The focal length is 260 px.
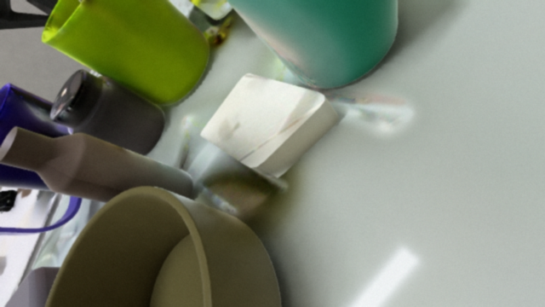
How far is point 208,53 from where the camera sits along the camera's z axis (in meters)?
0.239

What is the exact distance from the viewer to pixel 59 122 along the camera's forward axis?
198mm

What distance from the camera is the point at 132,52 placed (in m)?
0.194

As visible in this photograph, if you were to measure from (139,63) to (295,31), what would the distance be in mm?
144

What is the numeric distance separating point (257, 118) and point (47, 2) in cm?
28.2

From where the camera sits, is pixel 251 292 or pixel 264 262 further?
pixel 264 262

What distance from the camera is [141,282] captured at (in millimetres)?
163

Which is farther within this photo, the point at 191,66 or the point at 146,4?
the point at 191,66

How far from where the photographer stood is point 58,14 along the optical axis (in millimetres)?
215

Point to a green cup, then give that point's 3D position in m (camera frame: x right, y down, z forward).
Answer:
(125,53), at (-0.108, -0.074, 0.193)

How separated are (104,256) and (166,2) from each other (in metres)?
0.191

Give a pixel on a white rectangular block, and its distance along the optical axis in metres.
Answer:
(275,119), 0.145 metres

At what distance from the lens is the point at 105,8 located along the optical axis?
173 mm

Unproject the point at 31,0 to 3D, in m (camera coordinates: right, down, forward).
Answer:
(-0.637, -0.404, 0.689)

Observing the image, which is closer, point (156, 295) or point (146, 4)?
point (156, 295)

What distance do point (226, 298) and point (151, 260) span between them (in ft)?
0.329

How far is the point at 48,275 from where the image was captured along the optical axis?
0.575 feet

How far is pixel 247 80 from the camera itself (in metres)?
0.169

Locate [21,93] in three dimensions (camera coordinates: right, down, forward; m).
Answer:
(-0.200, -0.048, 0.208)
